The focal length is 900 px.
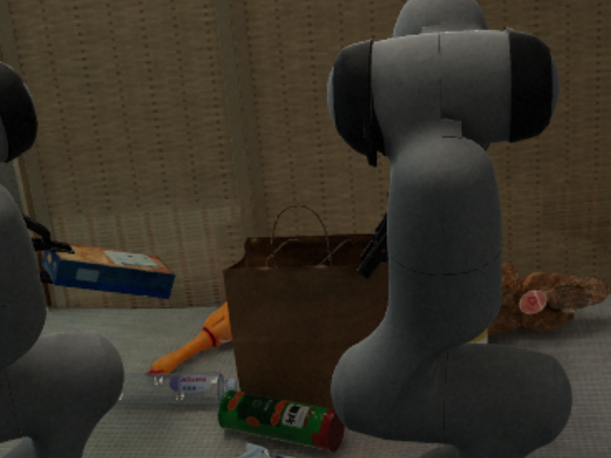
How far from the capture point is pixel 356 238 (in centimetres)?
158.2

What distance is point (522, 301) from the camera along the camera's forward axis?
1.64 metres

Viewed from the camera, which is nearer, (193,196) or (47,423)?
(47,423)

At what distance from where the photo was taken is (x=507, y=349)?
0.94 m

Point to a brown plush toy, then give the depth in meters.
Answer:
[560,299], 1.719 meters

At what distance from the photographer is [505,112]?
2.699 feet

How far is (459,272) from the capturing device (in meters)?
0.82

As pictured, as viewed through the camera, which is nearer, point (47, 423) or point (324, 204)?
point (47, 423)

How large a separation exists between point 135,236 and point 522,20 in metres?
0.94

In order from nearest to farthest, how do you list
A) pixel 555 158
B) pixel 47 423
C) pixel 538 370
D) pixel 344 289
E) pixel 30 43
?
pixel 538 370 → pixel 47 423 → pixel 344 289 → pixel 30 43 → pixel 555 158

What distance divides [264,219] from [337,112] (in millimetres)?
1152

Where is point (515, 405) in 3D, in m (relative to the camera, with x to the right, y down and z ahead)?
(0.213, 0.179, 0.899)

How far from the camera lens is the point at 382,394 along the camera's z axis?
921 mm

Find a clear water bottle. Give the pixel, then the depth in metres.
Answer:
(181, 390), 1.593 metres

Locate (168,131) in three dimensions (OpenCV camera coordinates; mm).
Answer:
(-290, -205, 1915)

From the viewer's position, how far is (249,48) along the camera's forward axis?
6.124 ft

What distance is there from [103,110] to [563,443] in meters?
1.12

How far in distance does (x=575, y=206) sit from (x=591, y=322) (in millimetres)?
308

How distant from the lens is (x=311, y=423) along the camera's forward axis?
143.3 centimetres
